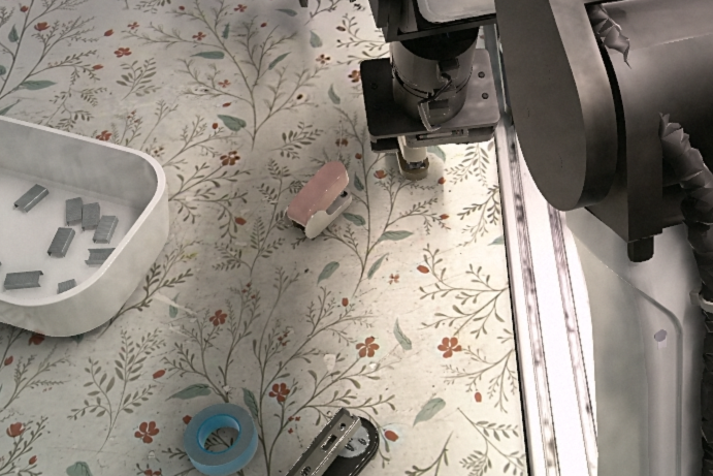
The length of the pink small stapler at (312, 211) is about 6.4 cm.
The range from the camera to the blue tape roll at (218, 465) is 56.1 cm.
